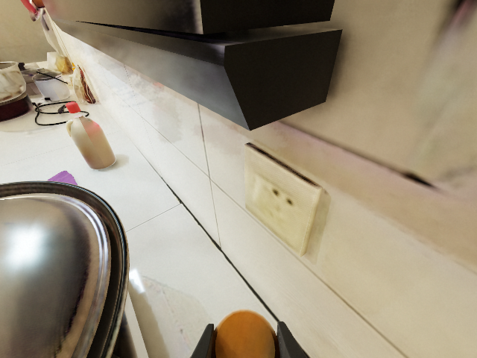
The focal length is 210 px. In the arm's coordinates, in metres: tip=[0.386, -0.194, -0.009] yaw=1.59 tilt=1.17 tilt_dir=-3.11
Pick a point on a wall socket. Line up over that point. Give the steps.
Wall socket: at (299, 198)
Going straight down, the gripper lands at: (246, 352)
Gap right in the image ≈ 0.048 m
Gap up in the image ≈ 0.091 m
Image right, in the arm's axes = (cos(yaw), sin(yaw)) = (cos(1.59), sin(1.59)) = (-0.019, 1.000)
Image up, in the arm's axes = (-sin(yaw), cos(yaw)) = (-1.000, -0.019)
Move = gap right · image right + gap up · image up = 0.048 · (-0.019, 1.000) + 0.091 · (-1.000, -0.019) = (-0.092, 0.046) m
New position = tip + move = (0.386, -0.194) + (-0.092, 0.046) = (0.294, -0.148) m
Length of the move = √((-0.092)² + 0.046²) = 0.103 m
Lined up already (within 0.02 m)? 0.103 ≥ 0.02, so no
